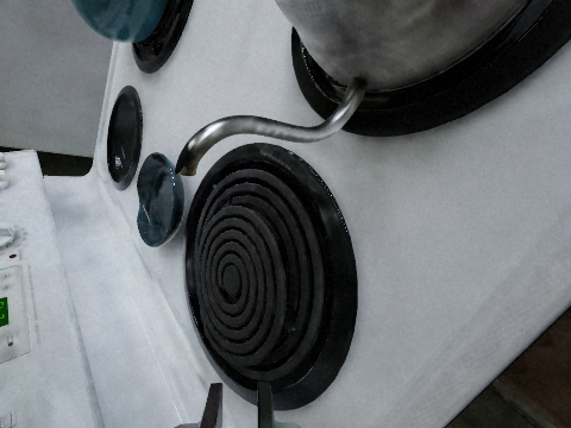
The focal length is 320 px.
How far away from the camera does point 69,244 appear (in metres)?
0.497

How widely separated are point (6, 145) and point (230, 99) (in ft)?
2.533

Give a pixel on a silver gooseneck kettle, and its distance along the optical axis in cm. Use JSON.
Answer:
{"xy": [393, 30], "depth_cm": 15.1}

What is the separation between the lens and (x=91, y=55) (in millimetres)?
754

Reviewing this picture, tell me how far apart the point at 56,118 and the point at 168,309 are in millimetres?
695

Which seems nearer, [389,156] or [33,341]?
[389,156]

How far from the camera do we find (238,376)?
1.014ft

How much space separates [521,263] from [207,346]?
0.956ft

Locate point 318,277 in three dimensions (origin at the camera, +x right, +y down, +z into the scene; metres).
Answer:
(0.022, 0.045, 0.230)

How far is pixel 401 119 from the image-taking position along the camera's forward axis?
0.197 metres

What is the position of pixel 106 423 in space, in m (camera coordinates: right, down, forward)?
(-0.185, 0.217, 0.307)

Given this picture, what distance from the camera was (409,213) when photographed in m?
0.198

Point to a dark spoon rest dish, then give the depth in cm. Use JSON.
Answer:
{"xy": [159, 201], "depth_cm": 43.0}

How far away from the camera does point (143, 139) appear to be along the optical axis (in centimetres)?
49.2

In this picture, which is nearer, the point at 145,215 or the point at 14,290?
the point at 14,290

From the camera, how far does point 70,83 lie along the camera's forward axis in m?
0.756

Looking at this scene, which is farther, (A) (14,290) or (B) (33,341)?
(A) (14,290)

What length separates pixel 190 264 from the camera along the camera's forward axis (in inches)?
14.87

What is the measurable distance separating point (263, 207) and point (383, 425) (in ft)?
0.566
